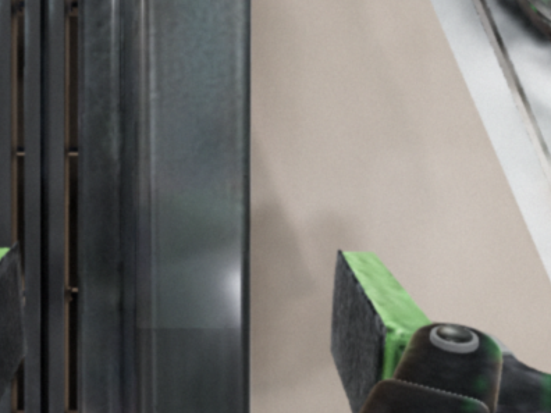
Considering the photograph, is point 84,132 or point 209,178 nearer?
point 209,178

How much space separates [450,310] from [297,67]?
3.81 inches

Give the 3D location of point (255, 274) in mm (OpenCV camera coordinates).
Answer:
(-7, 23, 218)

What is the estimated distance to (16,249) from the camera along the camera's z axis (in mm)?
124

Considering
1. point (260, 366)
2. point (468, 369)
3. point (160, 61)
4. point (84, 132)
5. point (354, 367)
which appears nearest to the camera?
point (468, 369)

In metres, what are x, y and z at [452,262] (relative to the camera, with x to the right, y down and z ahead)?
(0.059, 0.019, 0.226)

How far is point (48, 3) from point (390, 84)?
0.113m

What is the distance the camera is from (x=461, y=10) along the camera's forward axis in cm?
36.0

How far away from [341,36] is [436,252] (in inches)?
3.12

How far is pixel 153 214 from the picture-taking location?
16.4 centimetres

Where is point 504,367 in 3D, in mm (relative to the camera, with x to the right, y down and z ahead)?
(32, 23, 94)

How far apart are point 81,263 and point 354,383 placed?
0.333 ft

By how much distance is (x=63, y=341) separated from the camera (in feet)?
0.607

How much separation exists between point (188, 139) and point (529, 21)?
0.266 metres

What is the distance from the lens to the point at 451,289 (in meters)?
0.226

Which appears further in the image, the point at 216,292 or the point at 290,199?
the point at 290,199

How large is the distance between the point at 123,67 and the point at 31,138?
3.4 centimetres

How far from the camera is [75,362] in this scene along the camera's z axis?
0.212 meters

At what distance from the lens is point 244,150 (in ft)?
0.548

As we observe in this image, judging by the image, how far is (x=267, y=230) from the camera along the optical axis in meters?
0.219

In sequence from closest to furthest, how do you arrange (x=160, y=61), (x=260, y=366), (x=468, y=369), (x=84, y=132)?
1. (x=468, y=369)
2. (x=160, y=61)
3. (x=84, y=132)
4. (x=260, y=366)

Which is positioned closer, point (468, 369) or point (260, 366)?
point (468, 369)

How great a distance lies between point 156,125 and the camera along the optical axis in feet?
0.540
